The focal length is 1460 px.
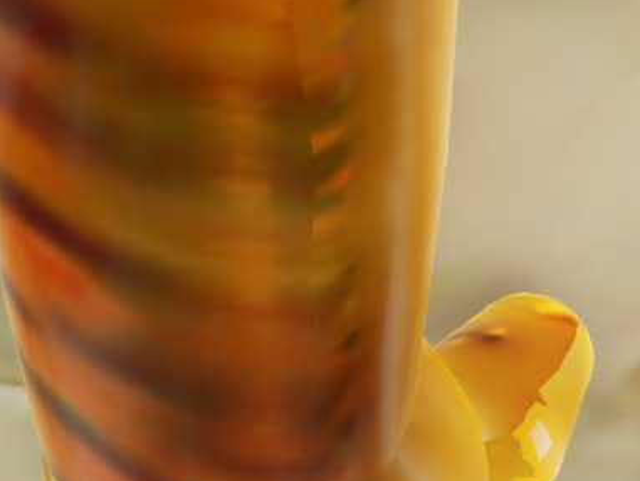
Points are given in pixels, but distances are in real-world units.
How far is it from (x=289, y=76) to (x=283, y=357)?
0.021 m

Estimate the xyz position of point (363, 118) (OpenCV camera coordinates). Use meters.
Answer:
(0.002, -0.006, 0.077)

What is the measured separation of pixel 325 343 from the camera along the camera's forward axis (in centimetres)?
8.8

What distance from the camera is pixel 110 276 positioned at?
0.082 meters

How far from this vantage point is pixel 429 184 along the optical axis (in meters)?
0.088

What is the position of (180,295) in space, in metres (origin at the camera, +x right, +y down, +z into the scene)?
(-0.008, 0.003, 0.082)

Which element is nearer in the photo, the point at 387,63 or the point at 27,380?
the point at 387,63

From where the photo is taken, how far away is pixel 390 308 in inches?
3.57

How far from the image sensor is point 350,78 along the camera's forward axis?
74 mm

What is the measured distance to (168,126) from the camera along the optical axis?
0.072 meters

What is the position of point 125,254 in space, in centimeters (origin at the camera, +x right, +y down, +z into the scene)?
(-1.1, 0.1, 8.0)

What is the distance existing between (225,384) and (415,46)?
24mm

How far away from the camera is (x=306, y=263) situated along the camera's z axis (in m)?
0.082

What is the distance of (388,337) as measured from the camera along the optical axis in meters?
0.093

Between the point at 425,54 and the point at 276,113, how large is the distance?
11 millimetres

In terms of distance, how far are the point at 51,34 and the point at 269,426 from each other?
3.2 centimetres

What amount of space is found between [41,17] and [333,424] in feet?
0.118

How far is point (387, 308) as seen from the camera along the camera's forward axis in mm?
90

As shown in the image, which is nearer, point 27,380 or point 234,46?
point 234,46

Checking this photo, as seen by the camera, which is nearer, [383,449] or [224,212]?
[224,212]
